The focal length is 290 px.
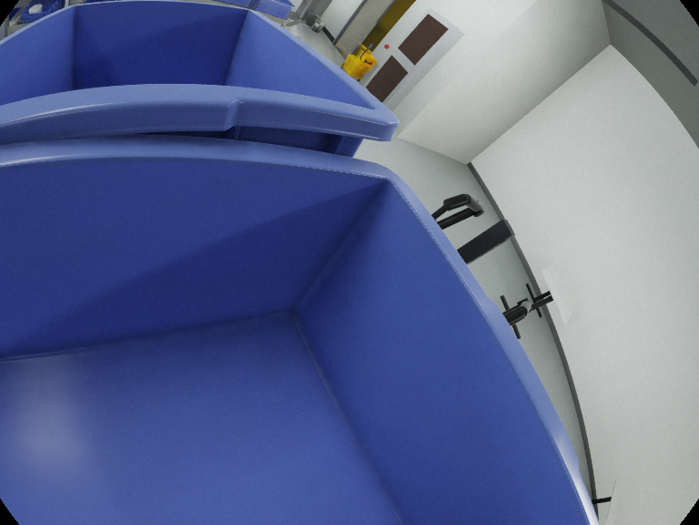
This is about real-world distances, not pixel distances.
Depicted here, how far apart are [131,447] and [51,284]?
0.404 ft

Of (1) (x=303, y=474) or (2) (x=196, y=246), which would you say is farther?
(1) (x=303, y=474)

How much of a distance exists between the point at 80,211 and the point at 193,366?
154 mm

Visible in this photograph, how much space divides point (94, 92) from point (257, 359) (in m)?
0.224

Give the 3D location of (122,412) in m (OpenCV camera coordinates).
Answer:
(-0.164, 0.108, 0.145)

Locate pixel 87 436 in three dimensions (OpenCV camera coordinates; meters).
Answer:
(-0.183, 0.121, 0.117)

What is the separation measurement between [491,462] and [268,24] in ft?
1.715

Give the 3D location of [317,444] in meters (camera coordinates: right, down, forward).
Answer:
(-0.027, 0.152, 0.210)

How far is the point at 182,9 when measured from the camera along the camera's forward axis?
300 mm

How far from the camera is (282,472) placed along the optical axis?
0.594 feet

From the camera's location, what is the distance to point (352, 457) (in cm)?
21.6

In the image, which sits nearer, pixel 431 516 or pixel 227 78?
pixel 431 516

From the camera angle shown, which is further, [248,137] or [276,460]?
[276,460]

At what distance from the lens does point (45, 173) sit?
0.064 meters

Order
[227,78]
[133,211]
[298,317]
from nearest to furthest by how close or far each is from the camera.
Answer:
[133,211]
[298,317]
[227,78]

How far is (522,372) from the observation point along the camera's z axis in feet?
0.429

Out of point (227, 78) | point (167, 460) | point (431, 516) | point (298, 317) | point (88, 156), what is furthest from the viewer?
point (227, 78)

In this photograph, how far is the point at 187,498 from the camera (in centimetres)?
13.3

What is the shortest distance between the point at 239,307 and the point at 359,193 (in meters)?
0.135

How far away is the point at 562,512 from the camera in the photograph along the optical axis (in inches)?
3.72

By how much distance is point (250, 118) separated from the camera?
0.121m

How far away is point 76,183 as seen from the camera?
77 mm

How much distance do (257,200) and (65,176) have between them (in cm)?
9.6
